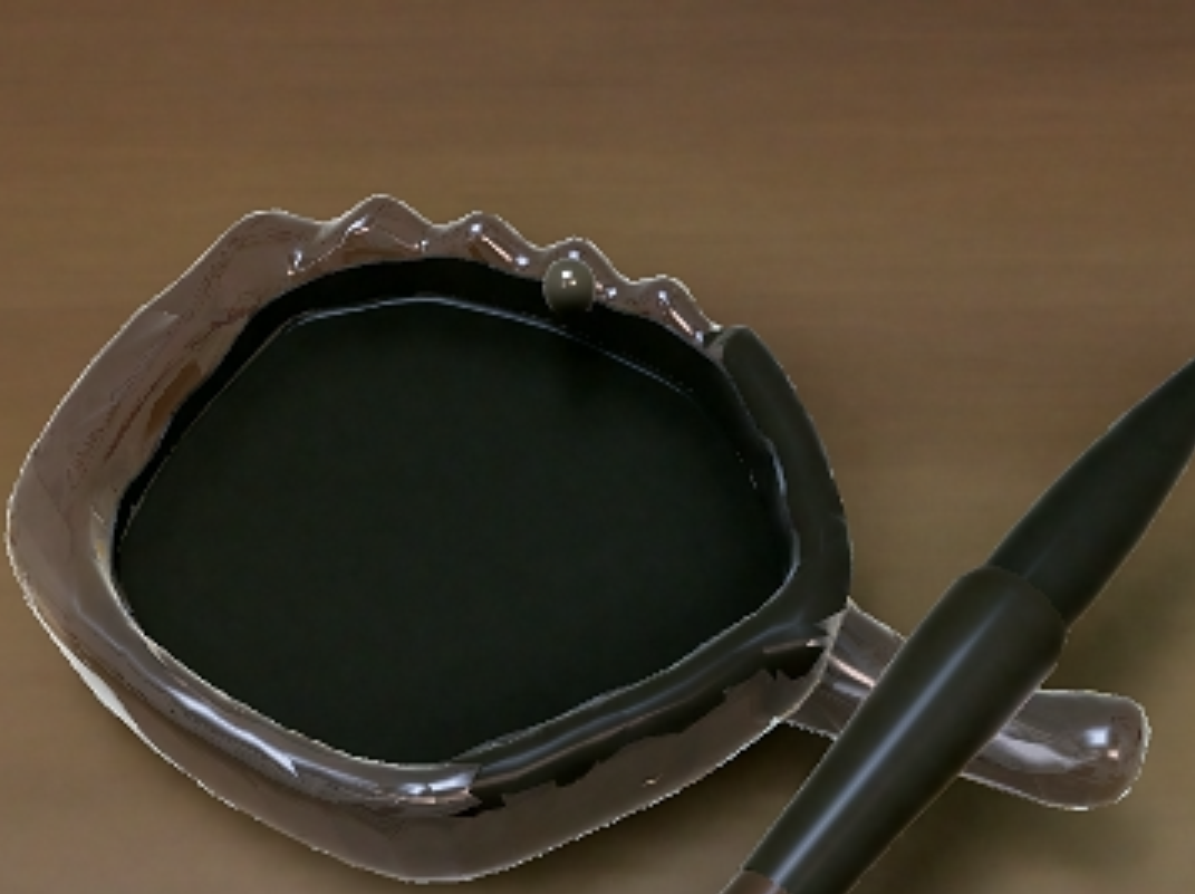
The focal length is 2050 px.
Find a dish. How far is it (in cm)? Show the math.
Location: (339, 430)
Endpoints: (72, 662), (789, 378)
Apparent size = √((789 − 72)² + (662 − 378)²) = 771 px
True size ≈ 7.1 cm
Distance = focal length × true size / apparent size = 2050 × 7.1 / 771 = 18.9 cm
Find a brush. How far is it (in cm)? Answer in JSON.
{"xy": [938, 704], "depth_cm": 17.1}
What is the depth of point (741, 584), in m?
0.196
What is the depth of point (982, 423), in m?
0.224
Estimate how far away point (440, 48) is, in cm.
25.6
